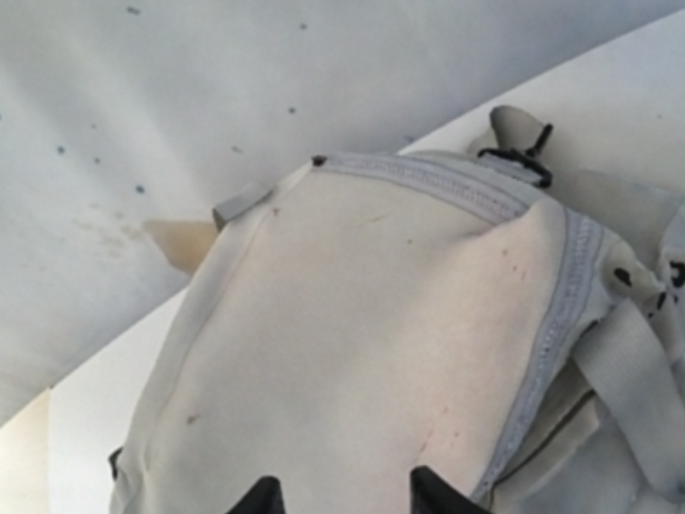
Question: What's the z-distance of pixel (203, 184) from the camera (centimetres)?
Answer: 42.0

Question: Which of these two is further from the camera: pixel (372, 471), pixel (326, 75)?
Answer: pixel (326, 75)

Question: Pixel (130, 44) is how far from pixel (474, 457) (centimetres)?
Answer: 37.3

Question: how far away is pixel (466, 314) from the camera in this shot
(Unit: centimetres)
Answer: 16.5

